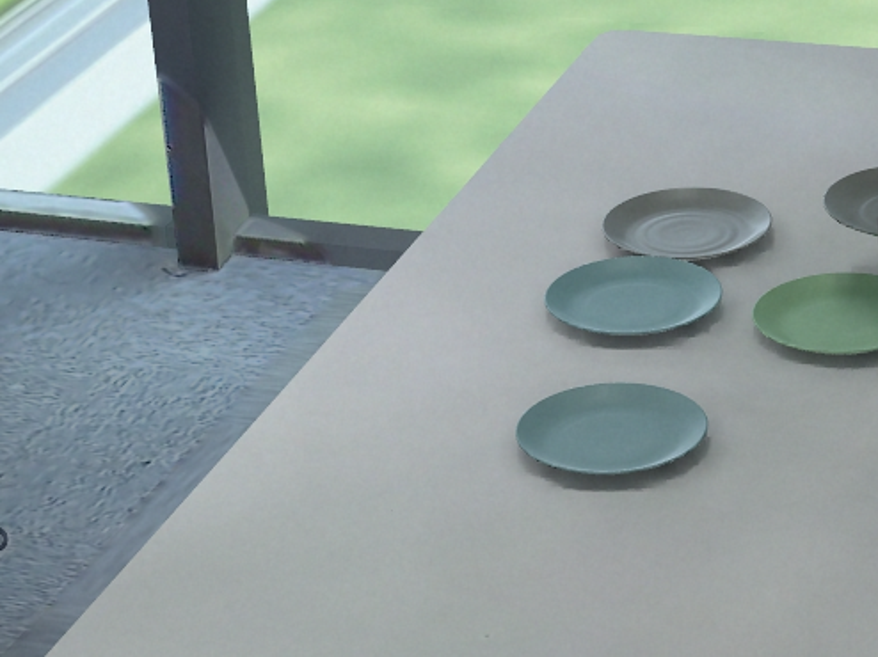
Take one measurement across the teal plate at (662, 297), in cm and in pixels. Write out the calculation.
Physical size ≈ 18.2 cm
Opposite edges: (543, 295), (721, 295)
Size in the image = 721 - 543 = 178 px
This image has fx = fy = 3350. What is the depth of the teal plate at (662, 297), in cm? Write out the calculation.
Depth = focal length * physical size / size in the image = 3350 * 18.2 / 178 = 342.5 cm
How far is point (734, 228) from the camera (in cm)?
360.4
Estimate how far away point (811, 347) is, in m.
3.34
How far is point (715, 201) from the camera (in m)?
3.66
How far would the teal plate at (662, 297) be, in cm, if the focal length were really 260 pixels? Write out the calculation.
Depth = focal length * physical size / size in the image = 260 * 18.2 / 178 = 26.6 cm
